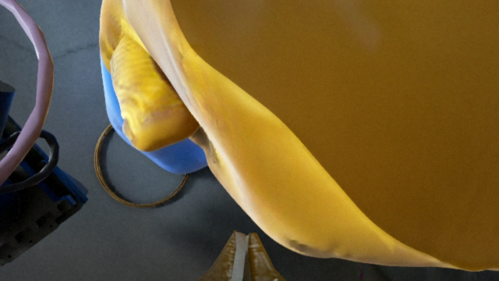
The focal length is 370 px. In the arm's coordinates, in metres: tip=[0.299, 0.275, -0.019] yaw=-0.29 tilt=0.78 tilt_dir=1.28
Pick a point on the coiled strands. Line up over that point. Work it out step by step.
Coiled strands: at (153, 204)
Spot straight below the gripper: (243, 208)
Gap right in the image: about -0.113 m
Gap up in the image: about -0.040 m
Image right, in the arm's axes = (cos(yaw), sin(yaw)) = (cos(-0.29), sin(-0.29)) = (0.958, -0.286)
Image up, in the arm's axes = (-sin(yaw), cos(yaw)) = (0.286, 0.958)
Move = gap right * image right + gap up * image up = -0.113 * (0.958, -0.286) + (-0.040) * (0.286, 0.958) = (-0.120, -0.006) m
New position = tip + move = (0.299, 0.275) + (-0.120, -0.006) = (0.179, 0.269) m
Length of the move = sqrt((-0.120)^2 + (-0.006)^2) = 0.120 m
Lined up to begin with (within 0.02 m)? 0.120 >= 0.02, so no
